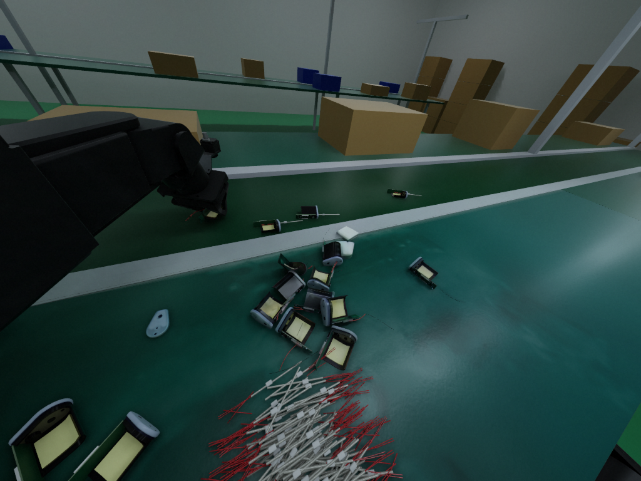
Q: Which one is less deep in the scene, the grey rail at pixel 94,278 or the point at 556,480?
[A] the grey rail at pixel 94,278
[B] the point at 556,480
A: B
Q: For the log: distance between the grey rail at pixel 94,278 and the component at pixel 55,429?
[A] 10.2 centimetres
[B] 18.7 centimetres
[C] 5.6 centimetres
[D] 3.1 centimetres
A: B
Q: How far apart, point to point, are the point at 526,240 and the point at 516,166?
[A] 86.2 centimetres
[B] 139.9 centimetres
A: A
Q: What depth does the camera see the component at pixel 55,429 at?
[A] 17.6 centimetres
[B] 12.3 centimetres
A: A
Q: Quick one: how much further out is the point at 516,166 than the point at 526,240?
[A] 28.9 centimetres
[B] 7.8 centimetres
[C] 55.7 centimetres
[D] 15.0 centimetres
A: C
